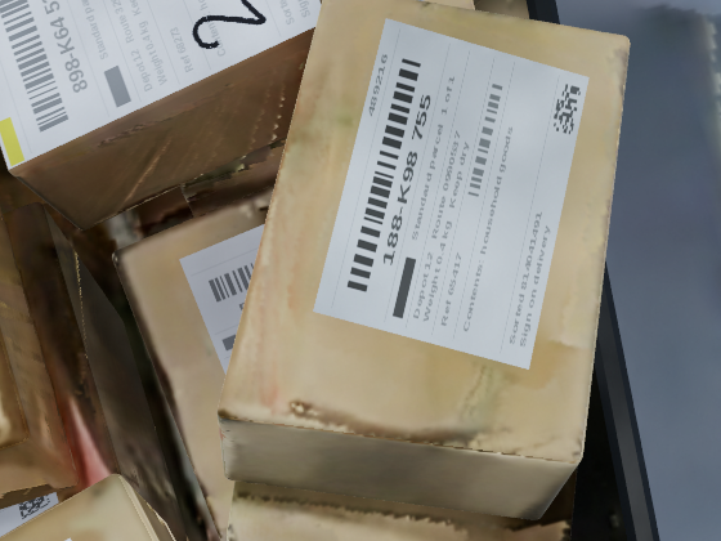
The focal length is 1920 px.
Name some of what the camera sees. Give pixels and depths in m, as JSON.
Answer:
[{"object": "parcel", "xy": [492, 208], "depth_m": 0.585}]

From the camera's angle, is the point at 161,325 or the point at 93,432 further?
the point at 161,325

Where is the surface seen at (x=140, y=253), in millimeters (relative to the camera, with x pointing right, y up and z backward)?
(-90, 7, -787)

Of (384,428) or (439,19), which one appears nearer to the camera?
(384,428)

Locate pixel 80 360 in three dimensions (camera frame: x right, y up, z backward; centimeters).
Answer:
(-10.5, -3.4, -71.8)

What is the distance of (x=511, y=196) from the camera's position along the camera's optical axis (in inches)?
23.10

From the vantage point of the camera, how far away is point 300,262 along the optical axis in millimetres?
578

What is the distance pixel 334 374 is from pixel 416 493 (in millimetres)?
81

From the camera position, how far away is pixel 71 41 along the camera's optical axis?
676mm

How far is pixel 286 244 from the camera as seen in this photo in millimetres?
580

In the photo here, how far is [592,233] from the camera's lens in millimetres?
585

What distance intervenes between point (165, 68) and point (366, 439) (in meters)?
0.17

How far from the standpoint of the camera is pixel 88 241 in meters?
0.92

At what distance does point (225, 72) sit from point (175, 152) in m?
0.06

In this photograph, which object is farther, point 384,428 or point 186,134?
point 186,134

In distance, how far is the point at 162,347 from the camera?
77.5 centimetres

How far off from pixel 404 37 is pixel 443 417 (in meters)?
0.12

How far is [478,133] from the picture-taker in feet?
1.95
